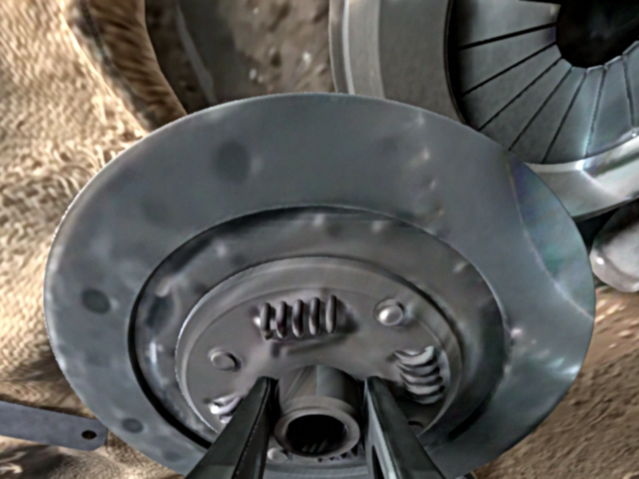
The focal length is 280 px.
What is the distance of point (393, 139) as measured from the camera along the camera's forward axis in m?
0.062

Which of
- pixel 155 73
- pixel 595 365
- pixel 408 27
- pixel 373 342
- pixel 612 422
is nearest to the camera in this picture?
pixel 373 342

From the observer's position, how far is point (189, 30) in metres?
0.148

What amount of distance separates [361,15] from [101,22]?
111mm

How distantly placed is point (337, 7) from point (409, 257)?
0.134 metres

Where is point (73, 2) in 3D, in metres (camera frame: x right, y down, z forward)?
(-0.098, -0.095, 0.113)

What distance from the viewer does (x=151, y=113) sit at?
0.136m

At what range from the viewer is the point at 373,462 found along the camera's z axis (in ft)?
0.251

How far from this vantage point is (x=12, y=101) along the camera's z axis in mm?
152

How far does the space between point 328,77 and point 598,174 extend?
0.155m

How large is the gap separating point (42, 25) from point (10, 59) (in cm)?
3.1

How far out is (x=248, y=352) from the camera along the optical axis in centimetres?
8.6

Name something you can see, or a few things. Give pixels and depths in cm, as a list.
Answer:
- dark metal saw blade (58,429): 19.9 cm

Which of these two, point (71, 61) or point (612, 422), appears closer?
point (71, 61)

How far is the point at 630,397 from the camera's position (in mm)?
265

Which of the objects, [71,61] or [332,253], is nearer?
[332,253]

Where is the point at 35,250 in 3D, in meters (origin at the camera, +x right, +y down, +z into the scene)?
(-0.170, 0.007, 0.171)

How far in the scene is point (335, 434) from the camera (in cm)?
8.8
